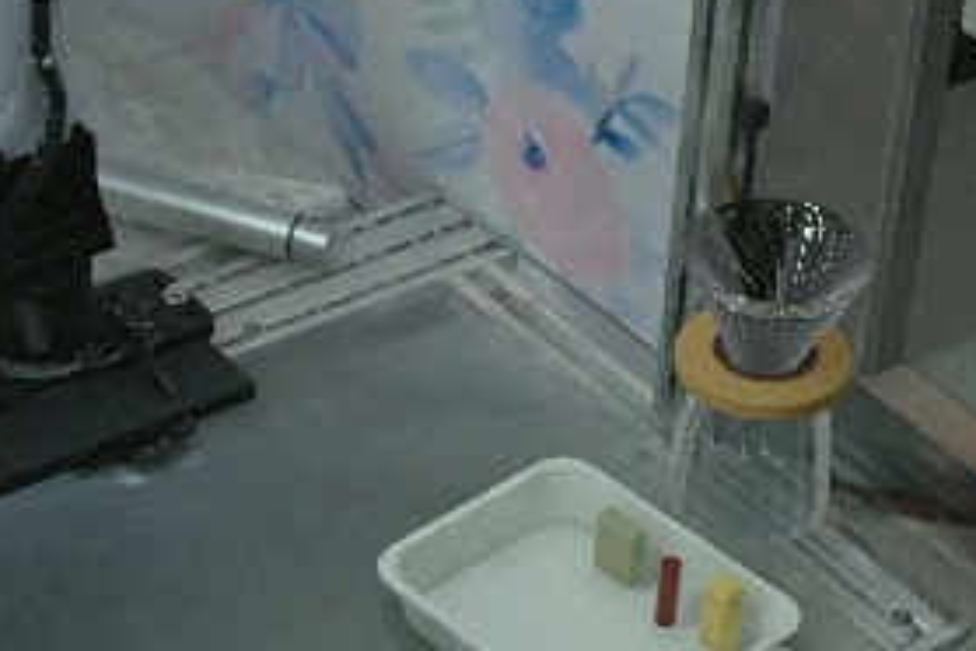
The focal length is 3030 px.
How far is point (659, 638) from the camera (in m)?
1.66
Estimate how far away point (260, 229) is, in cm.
189.4
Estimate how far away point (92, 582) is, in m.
1.64
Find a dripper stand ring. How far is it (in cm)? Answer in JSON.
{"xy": [778, 397], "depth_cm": 167.4}
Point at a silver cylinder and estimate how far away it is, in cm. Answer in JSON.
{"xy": [180, 204], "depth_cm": 189.7}
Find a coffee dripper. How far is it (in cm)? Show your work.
Location: (771, 281)
Edges: (683, 257), (878, 257)
Span in the image = 878 − 683 = 195 px
Physical span ≈ 10.8 cm
Depth = focal length × physical span / span in the image = 3030 × 10.8 / 195 = 167.8 cm
